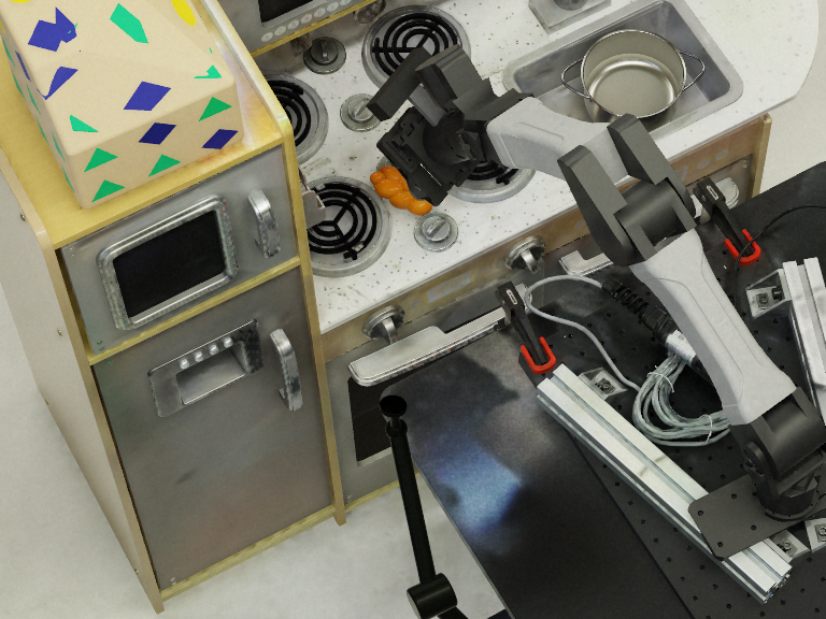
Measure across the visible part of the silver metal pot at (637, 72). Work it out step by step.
Physical size ≈ 13.1 cm
Edge pixels: (589, 48), (676, 110)
Size in pixels = sqrt((676 - 589)^2 + (110 - 48)^2) = 107 px
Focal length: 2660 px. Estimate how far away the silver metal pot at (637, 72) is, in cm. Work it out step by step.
Depth = focal length * physical size / size in pixels = 2660 * 13.1 / 107 = 325.7 cm
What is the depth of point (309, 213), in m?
2.889
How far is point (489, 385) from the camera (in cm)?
290.0
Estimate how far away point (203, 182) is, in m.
2.699
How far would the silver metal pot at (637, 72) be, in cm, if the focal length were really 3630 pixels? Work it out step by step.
Depth = focal length * physical size / size in pixels = 3630 * 13.1 / 107 = 444.4 cm
